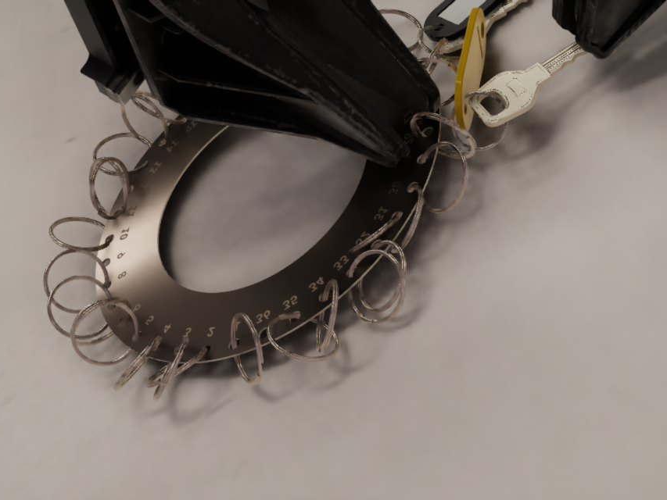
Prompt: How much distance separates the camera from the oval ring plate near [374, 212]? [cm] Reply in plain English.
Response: Along the camera's viewing axis, the oval ring plate near [374, 212] is 48.3 cm out.

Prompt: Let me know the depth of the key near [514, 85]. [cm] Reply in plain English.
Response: The photo places the key near [514, 85] at a depth of 47.9 cm.

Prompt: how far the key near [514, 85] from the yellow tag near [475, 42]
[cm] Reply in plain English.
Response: The vector from the key near [514, 85] to the yellow tag near [475, 42] has a length of 2.8 cm.

